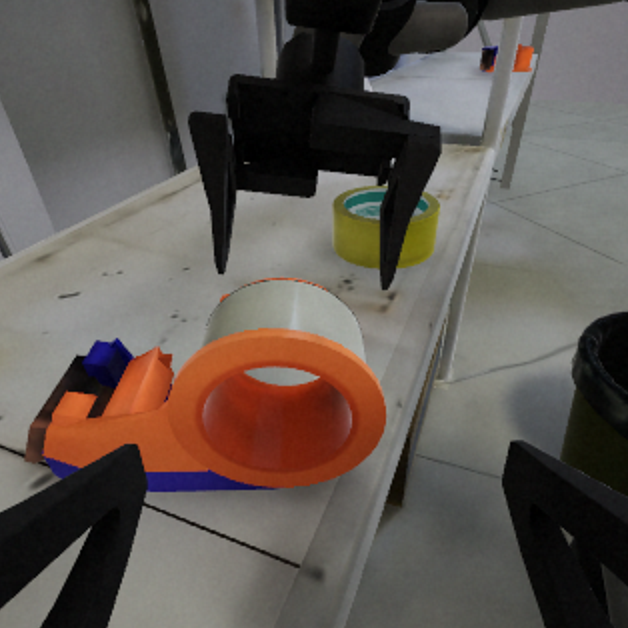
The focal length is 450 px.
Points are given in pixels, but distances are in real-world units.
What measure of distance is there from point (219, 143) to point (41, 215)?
1.247ft

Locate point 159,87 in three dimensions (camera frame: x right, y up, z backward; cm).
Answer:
(-25.2, 36.5, -77.1)

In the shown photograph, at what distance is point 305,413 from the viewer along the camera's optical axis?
0.745ft

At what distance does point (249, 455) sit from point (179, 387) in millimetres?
52

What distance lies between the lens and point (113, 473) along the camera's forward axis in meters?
0.095

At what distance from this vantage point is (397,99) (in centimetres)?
25.7

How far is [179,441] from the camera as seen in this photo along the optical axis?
0.624 ft

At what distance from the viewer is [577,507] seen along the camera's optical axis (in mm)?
78

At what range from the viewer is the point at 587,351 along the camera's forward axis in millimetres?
644

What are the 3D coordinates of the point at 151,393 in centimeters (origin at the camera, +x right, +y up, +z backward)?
(-7.9, -4.1, -21.9)

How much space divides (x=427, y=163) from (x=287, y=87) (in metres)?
0.086

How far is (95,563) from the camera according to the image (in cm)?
9.1

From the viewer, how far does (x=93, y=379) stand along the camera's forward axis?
0.224m

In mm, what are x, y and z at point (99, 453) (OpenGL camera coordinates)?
(-94, -63, -197)

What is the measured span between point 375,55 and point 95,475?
0.318 meters

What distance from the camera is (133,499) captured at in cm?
10.4
